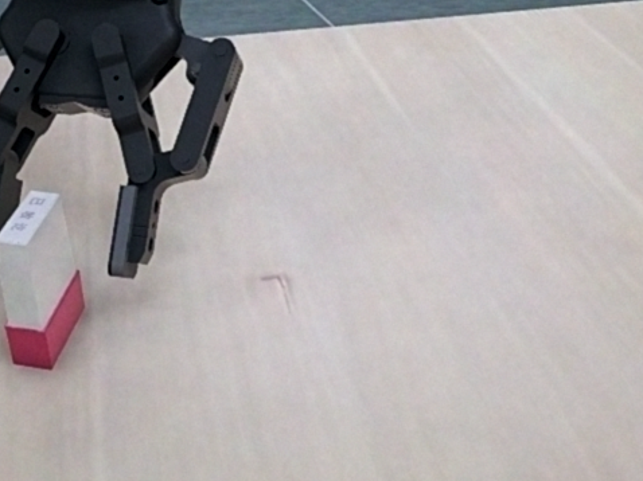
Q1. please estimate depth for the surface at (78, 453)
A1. Roughly 317 millimetres.

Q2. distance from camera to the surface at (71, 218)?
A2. Roughly 423 millimetres.

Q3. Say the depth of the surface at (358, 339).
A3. Roughly 369 millimetres.

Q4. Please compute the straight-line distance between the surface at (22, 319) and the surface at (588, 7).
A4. Roughly 509 millimetres.

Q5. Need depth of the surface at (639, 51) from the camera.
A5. Roughly 596 millimetres.

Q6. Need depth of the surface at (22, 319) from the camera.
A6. Roughly 330 millimetres.

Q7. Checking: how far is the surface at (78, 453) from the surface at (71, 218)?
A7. Roughly 145 millimetres.

